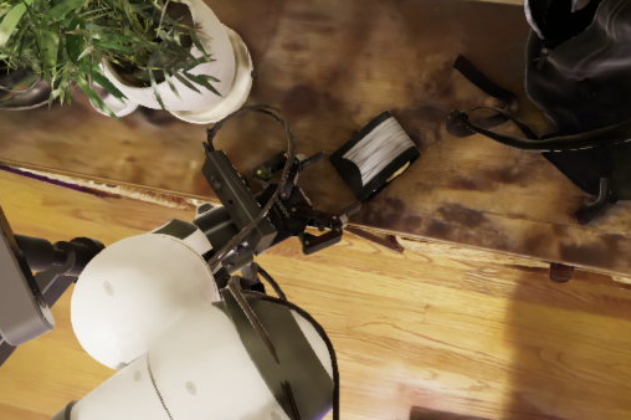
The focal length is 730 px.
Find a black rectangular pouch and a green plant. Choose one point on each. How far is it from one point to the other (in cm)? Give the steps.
Black rectangular pouch: pixel (381, 163), depth: about 104.9 cm
Green plant: pixel (159, 40), depth: about 100.6 cm
Difference in the image plane: about 34.6 cm
Depth difference = 104.9 - 100.6 = 4.3 cm
Distance = sqrt(difference in the image plane^2 + depth difference^2) = sqrt(34.6^2 + 4.3^2) = 34.9 cm
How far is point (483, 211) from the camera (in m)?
1.044
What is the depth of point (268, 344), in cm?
48.9
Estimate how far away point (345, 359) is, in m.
1.886
